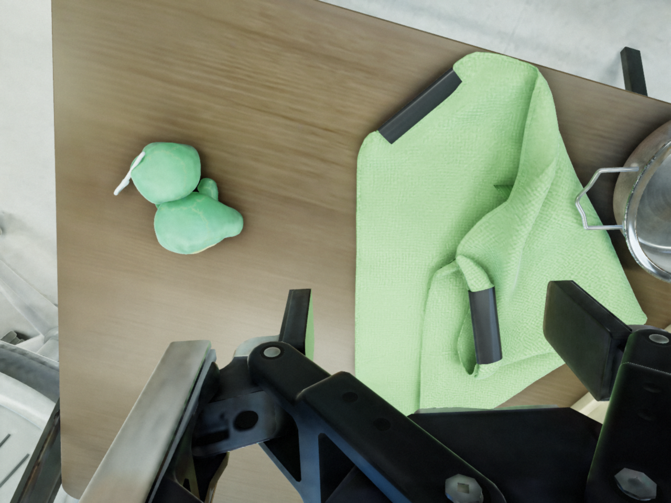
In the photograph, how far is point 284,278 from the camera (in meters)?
0.309

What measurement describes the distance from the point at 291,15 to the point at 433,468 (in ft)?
0.749

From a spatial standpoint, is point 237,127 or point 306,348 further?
point 237,127

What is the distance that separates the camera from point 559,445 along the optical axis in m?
0.085

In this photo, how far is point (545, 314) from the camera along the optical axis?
0.521 ft

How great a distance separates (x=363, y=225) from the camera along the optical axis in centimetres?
28.6

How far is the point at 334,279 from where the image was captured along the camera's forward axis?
306 millimetres

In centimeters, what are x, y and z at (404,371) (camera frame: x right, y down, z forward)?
(5.0, 8.7, 33.7)

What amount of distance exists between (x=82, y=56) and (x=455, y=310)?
265mm

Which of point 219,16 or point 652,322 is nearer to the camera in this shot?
point 219,16

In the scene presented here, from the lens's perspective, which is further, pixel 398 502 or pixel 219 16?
pixel 219 16

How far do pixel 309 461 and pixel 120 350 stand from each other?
11.56 inches

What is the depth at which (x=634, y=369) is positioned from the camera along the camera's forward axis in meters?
0.095

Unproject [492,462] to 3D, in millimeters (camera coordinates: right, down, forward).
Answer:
(27, 37, 81)

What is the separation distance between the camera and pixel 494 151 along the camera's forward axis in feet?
0.857

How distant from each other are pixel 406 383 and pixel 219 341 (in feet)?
0.455

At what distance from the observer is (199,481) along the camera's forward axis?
0.106 meters

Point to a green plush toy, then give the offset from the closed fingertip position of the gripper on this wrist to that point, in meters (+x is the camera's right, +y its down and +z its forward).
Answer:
[169,162], offset (-0.119, -0.063, 0.077)
